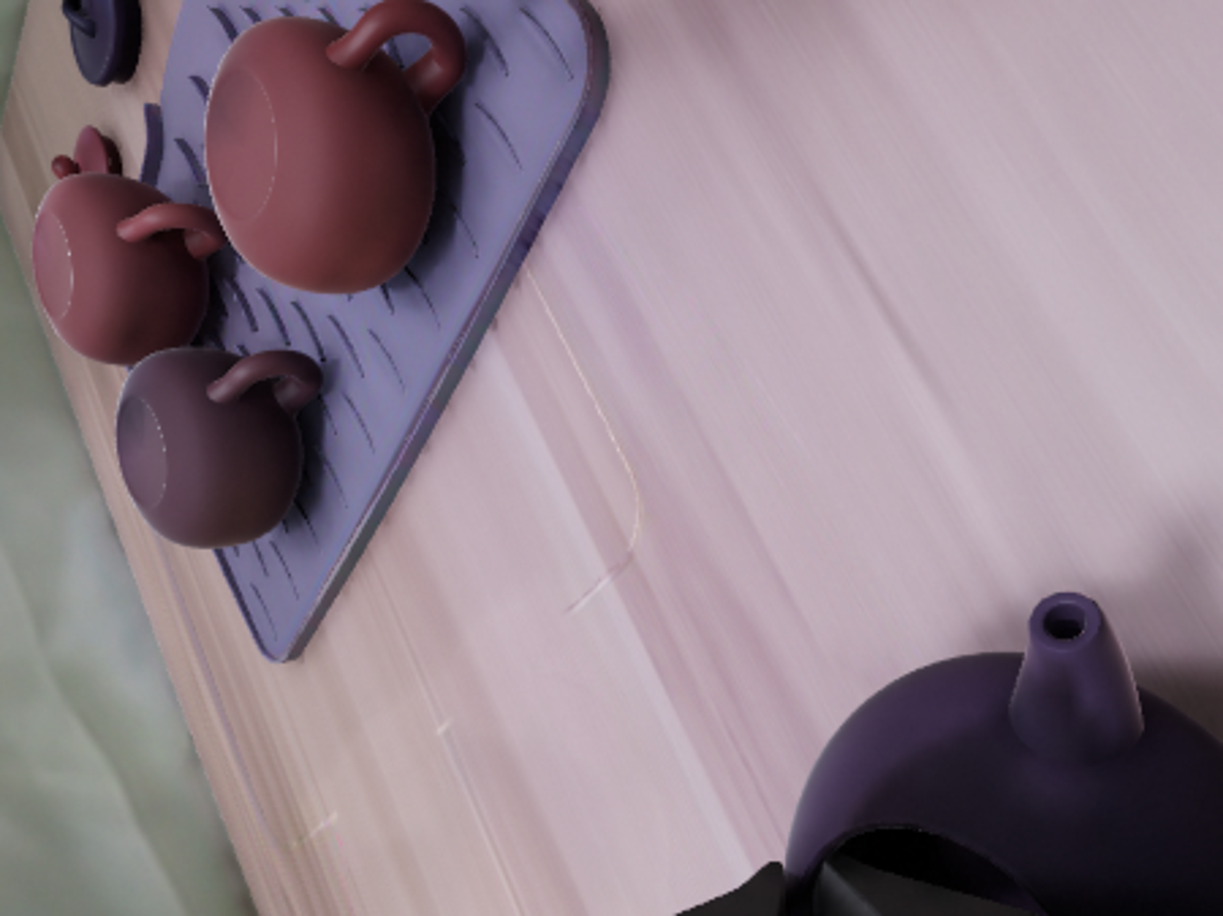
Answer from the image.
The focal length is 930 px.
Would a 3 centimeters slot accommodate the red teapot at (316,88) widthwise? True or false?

false

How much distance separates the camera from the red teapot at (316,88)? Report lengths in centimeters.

approximately 26.4 centimeters

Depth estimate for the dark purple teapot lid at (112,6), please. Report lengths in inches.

approximately 16.9 inches

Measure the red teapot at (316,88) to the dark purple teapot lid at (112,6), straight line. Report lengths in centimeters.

approximately 26.7 centimeters

